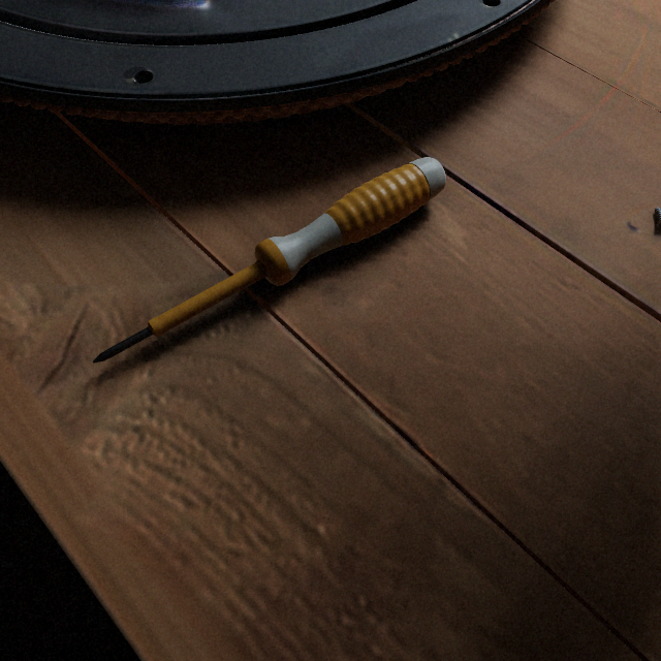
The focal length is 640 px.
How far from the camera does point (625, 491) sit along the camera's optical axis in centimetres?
18.6

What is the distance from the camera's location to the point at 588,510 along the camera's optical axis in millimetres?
183

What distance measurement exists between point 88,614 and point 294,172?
19.86 inches

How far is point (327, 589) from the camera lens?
172 millimetres

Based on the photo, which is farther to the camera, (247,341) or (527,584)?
(247,341)

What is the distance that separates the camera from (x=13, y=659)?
56.5 cm

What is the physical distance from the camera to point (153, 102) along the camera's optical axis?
22.7 cm

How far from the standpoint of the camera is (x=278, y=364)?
209 mm

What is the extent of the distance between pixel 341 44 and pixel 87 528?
0.189 m

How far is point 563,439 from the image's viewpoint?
7.66 inches

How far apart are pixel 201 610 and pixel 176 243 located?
128mm

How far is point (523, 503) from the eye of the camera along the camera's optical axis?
0.184m

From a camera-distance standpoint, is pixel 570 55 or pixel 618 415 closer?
pixel 618 415

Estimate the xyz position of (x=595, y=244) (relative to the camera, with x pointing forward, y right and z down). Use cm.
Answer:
(23.5, 9.7, -3.2)

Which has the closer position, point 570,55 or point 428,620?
point 428,620

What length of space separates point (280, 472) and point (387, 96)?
6.90 inches

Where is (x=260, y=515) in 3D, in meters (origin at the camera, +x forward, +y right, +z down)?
(0.183, -0.020, 0.053)
